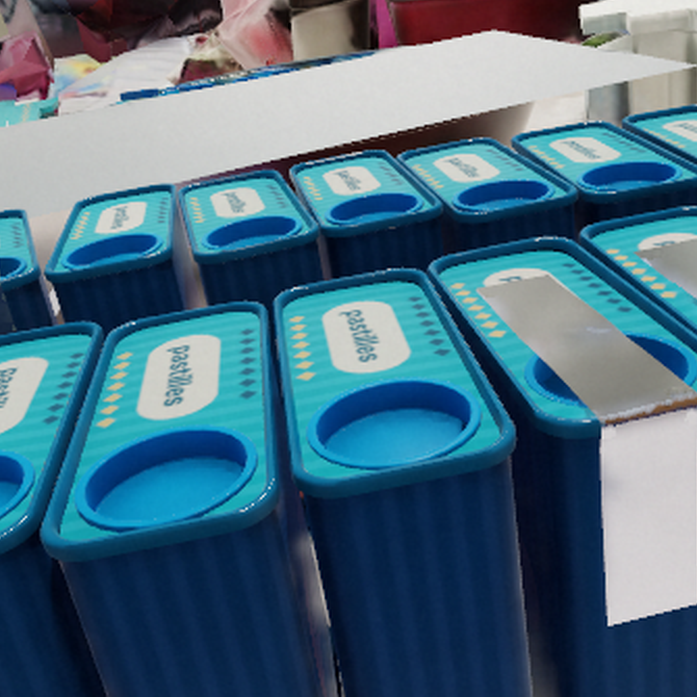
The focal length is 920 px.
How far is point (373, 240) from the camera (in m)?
0.244
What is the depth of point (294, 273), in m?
0.243
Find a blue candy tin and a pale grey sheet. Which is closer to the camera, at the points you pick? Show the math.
Blue candy tin: at (458, 621), depth ≈ 14.4 cm
Pale grey sheet: at (381, 102), depth ≈ 49.4 cm
Comparison: 14.4 < 49.4
Answer: blue candy tin
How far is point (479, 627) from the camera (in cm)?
14.5
